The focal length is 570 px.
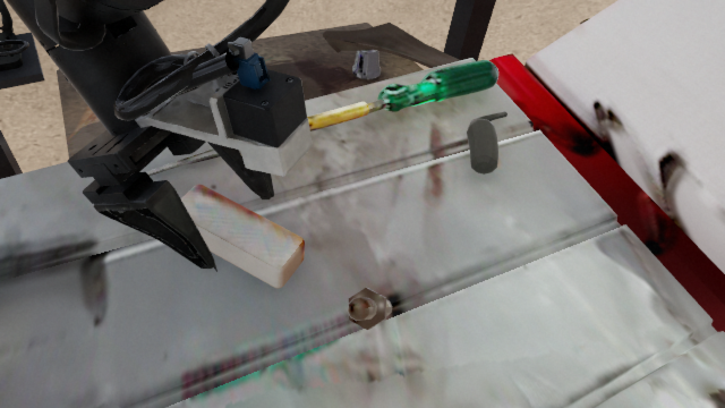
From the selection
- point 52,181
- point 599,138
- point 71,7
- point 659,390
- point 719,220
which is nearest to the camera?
point 71,7

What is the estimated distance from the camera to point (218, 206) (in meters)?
0.411

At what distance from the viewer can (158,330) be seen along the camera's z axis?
0.377 m

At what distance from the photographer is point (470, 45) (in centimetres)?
112.4

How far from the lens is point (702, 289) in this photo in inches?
19.05

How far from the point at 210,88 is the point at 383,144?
228 mm

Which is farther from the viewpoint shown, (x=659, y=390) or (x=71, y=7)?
(x=659, y=390)

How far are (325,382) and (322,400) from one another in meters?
0.012

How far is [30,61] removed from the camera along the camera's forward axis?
0.751 m

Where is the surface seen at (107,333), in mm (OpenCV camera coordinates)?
(-165, 84, 372)

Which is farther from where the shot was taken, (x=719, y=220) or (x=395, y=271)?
(x=719, y=220)

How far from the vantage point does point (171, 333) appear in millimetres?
377

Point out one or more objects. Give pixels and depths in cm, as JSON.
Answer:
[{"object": "upright bolt", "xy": [369, 303], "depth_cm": 32.5}, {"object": "whitish rectangular block", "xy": [224, 232], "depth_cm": 39.7}, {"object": "green handled screwdriver", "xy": [449, 79], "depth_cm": 52.8}, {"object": "dark grey curved strip", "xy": [393, 39], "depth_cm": 67.9}]

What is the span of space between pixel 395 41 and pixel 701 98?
330mm

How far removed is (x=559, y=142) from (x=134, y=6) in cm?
45.2

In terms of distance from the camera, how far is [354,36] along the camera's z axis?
0.674 meters

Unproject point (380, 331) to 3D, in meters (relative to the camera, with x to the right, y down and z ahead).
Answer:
(0.012, 0.087, 0.393)

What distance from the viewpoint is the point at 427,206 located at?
46.8cm
